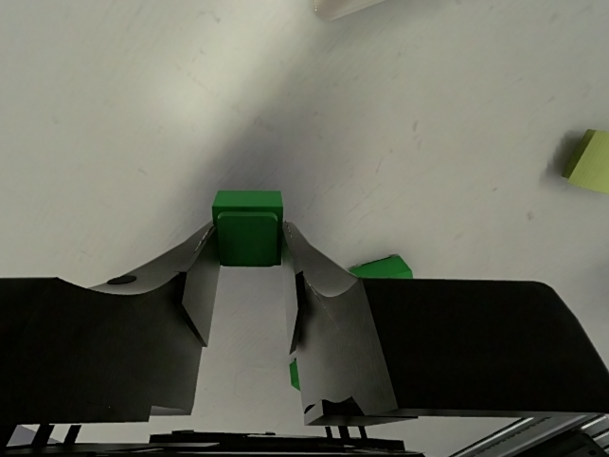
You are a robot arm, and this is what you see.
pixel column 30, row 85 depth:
14.0 centimetres
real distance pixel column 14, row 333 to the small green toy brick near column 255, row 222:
10.0 centimetres
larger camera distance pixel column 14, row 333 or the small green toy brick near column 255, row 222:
the small green toy brick near column 255, row 222
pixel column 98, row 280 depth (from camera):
20.6 centimetres
